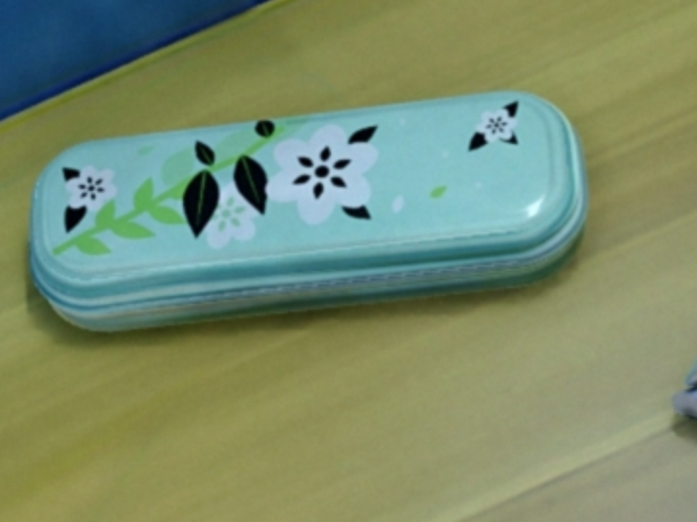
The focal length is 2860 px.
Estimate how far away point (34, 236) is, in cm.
115.7
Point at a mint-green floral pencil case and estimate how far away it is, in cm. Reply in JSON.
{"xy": [458, 230], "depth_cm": 111.0}
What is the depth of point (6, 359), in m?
1.171
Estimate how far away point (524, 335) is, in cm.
112.5
